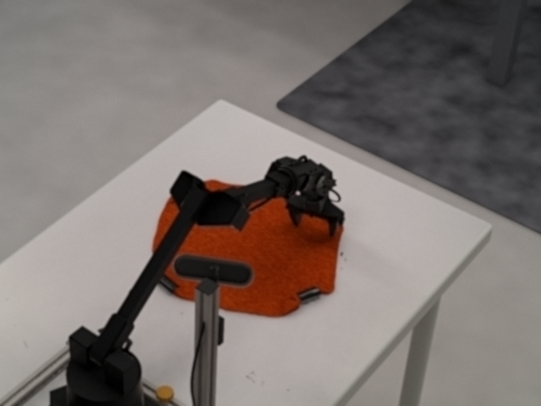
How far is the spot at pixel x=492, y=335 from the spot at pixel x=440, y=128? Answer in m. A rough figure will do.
0.8

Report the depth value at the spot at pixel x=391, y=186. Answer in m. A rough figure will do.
2.1

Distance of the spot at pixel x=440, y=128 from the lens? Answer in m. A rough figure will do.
3.5

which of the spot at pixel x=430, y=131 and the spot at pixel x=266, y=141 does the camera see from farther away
spot at pixel x=430, y=131

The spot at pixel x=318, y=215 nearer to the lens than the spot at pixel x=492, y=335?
Yes.

